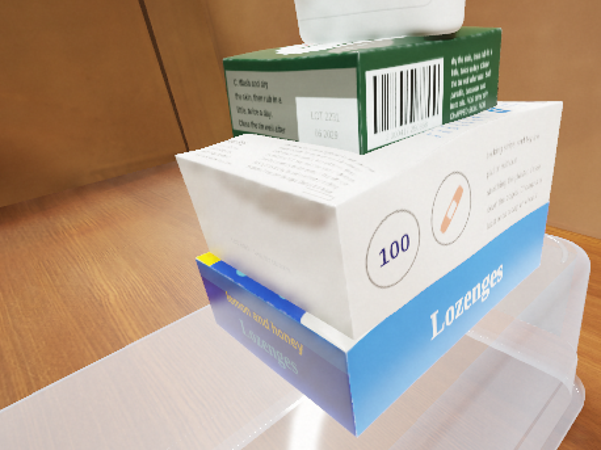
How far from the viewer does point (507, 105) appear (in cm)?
13.2

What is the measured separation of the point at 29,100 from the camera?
2.418 ft

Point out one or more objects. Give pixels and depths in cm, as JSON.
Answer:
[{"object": "white box", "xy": [320, 234], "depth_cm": 8.9}, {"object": "small dark green box", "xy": [381, 88], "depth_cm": 9.8}]

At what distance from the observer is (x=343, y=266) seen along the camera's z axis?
0.285 ft

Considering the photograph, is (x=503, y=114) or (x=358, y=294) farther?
(x=503, y=114)

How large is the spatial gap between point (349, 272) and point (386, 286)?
1.5 cm

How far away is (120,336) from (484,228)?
12.38 inches

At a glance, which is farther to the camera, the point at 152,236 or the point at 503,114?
the point at 152,236

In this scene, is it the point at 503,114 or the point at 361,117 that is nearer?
the point at 361,117

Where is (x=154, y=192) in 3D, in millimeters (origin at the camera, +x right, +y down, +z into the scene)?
(-223, -47, 704)

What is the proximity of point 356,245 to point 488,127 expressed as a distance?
0.197ft

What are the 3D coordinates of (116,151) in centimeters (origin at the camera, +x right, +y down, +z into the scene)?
(-32.2, -12.6, 82.0)

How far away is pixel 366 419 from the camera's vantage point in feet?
0.343

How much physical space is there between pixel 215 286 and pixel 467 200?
0.090 m

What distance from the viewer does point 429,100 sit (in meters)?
0.109

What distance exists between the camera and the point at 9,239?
600 mm

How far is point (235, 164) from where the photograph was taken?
0.117 m

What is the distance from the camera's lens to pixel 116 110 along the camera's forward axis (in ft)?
2.640
